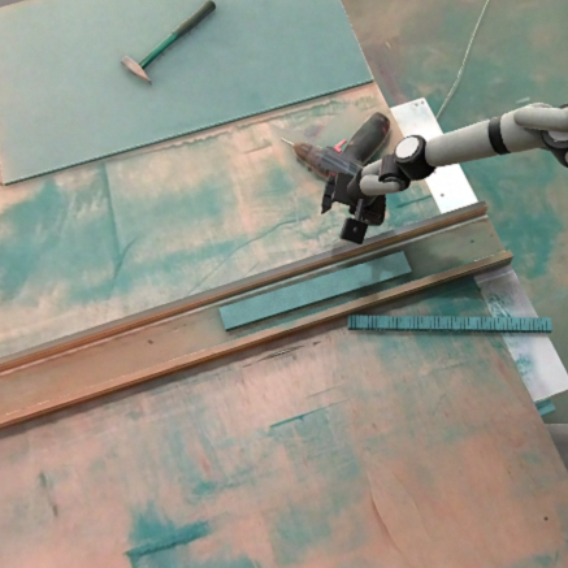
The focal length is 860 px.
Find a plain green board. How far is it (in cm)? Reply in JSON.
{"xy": [325, 285], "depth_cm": 176.2}
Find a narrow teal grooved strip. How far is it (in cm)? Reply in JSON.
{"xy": [420, 325], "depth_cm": 171.7}
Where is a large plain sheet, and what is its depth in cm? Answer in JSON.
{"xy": [81, 109], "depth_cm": 205.1}
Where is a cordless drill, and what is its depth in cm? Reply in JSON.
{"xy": [364, 146], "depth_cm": 188.0}
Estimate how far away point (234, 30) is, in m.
2.099
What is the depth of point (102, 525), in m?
1.638
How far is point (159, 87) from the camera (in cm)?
205.1
